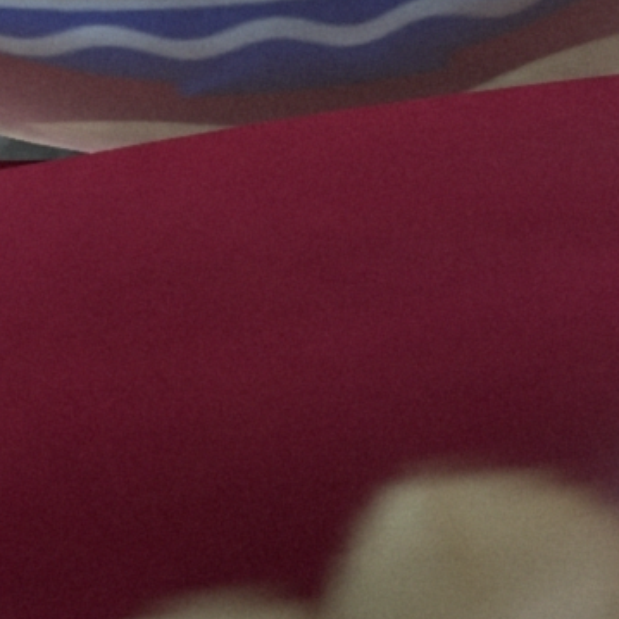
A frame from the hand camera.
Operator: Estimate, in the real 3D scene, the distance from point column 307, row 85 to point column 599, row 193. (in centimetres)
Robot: 3.6
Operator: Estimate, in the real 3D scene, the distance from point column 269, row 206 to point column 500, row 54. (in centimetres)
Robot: 3.6
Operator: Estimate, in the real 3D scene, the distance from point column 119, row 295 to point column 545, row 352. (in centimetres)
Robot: 2.5
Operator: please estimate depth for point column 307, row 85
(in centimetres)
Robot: 11.7
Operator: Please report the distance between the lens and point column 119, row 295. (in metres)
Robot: 0.090
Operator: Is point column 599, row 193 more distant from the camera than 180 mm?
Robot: no
